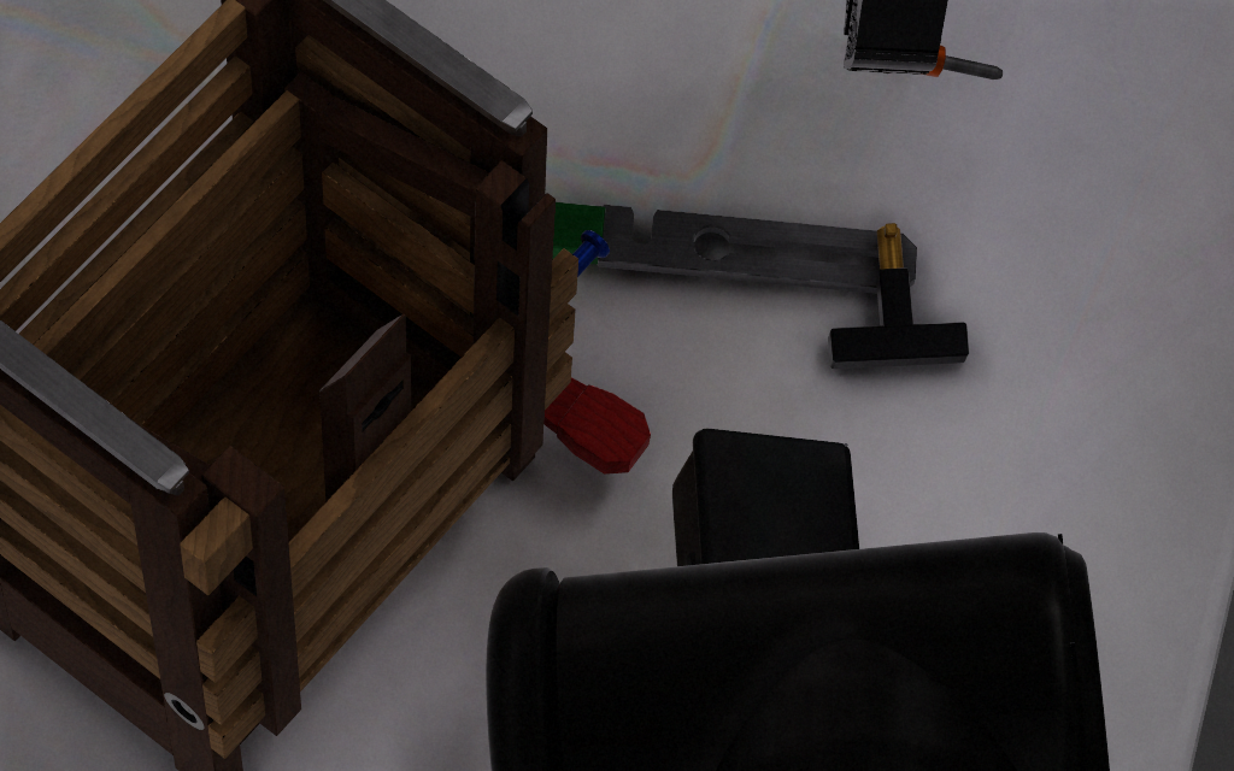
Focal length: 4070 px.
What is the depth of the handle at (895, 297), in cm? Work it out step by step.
Real size: about 4.8 cm
Opposite edges: (892, 222), (899, 366)
Size in pixels = sqrt((899 - 892)^2 + (366 - 222)^2) = 144 px
Depth = focal length * real size / size in pixels = 4070 * 4.8 / 144 = 135.7 cm
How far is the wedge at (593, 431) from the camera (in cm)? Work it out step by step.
Real size: about 2.3 cm
Opposite edges: (577, 456), (617, 396)
Size in pixels = sqrt((617 - 577)^2 + (456 - 396)^2) = 72 px
Depth = focal length * real size / size in pixels = 4070 * 2.3 / 72 = 130.0 cm
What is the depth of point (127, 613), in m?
1.20
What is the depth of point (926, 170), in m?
1.40
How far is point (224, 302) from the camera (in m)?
1.25
